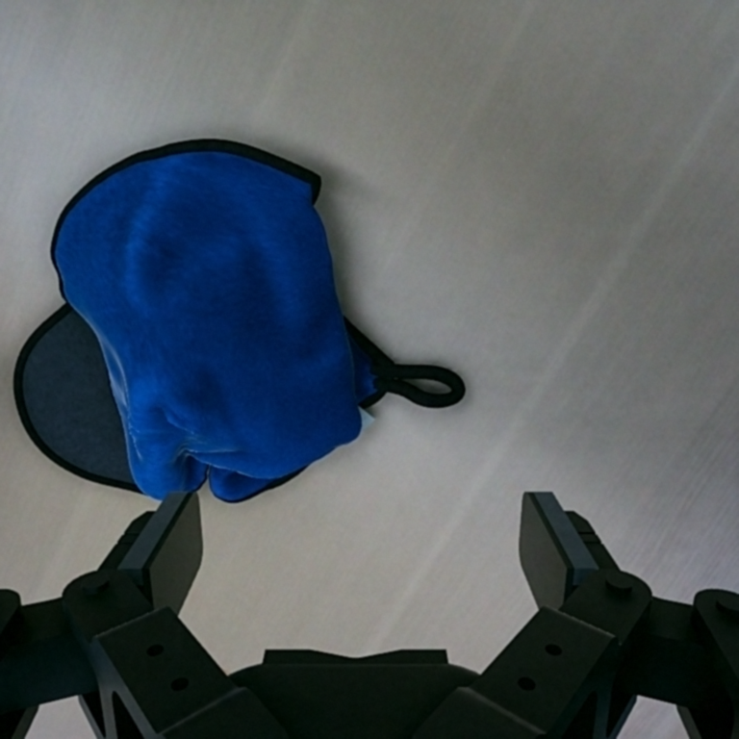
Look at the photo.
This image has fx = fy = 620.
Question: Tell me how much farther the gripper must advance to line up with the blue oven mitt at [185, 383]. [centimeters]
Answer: 8.1

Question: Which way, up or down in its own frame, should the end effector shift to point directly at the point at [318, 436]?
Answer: down

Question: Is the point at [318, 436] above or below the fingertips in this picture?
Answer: above

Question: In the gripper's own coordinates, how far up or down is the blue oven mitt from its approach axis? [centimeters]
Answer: up 1.2

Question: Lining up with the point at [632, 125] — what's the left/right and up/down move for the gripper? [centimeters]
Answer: right 12.4, up 11.4

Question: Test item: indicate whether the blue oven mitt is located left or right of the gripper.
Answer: left

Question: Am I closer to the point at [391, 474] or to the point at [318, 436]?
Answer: point at [318, 436]

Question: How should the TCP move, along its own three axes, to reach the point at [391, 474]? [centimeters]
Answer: right 1.4, down 6.3, forward 15.2

